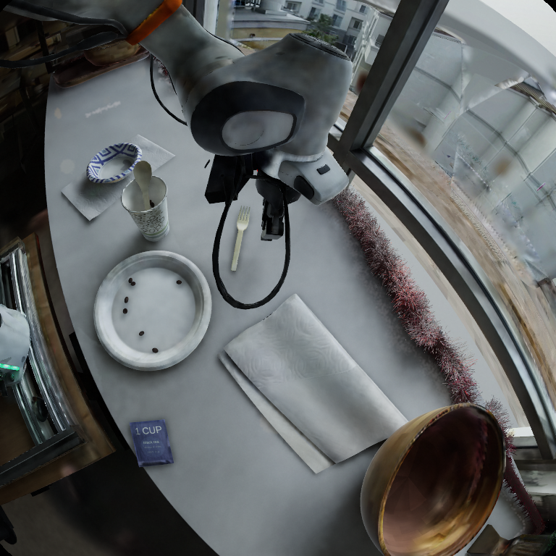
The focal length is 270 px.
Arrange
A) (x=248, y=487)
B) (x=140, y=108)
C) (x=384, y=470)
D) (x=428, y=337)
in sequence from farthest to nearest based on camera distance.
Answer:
(x=140, y=108) > (x=428, y=337) > (x=248, y=487) > (x=384, y=470)

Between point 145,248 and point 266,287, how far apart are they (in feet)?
0.84

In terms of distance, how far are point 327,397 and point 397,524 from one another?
31.7 centimetres

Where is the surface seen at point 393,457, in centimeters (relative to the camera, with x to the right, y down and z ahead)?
(16.0, 24.9, 28.5)

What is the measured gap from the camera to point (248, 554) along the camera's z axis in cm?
28.0

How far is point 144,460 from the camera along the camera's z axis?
1.060 feet

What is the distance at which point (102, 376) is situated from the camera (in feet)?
1.22

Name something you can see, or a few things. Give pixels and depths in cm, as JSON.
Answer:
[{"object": "large brown bowl", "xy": [434, 470], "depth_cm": 38.2}, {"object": "patterned paper bowl", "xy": [118, 153], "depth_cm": 56.3}, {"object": "pale yellow fork", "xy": [240, 228], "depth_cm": 53.6}, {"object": "paper cup", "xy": [152, 221], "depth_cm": 43.0}, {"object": "white plate", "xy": [179, 313], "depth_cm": 44.7}, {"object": "folded white paper towel", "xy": [287, 374], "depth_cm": 43.2}]

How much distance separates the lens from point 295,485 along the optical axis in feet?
1.17

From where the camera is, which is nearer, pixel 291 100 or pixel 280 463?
pixel 291 100

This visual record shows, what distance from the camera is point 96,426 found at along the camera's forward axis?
37.5 cm

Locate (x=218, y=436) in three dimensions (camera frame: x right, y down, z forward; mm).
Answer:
(-98, 260, 374)

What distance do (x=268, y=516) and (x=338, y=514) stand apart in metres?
0.13

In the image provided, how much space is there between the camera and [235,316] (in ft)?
1.53

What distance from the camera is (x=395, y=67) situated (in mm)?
424

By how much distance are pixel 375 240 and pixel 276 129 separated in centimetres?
38.3

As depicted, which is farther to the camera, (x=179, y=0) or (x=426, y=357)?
(x=426, y=357)

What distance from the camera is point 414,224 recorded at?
1.981ft
